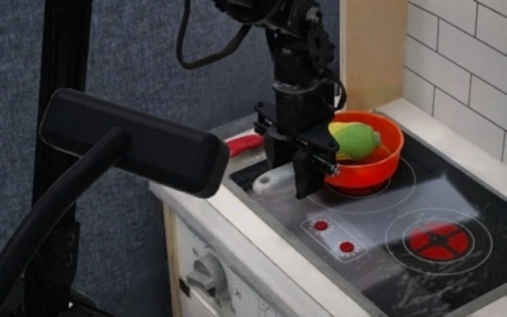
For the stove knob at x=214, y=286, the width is 0.028 metres.
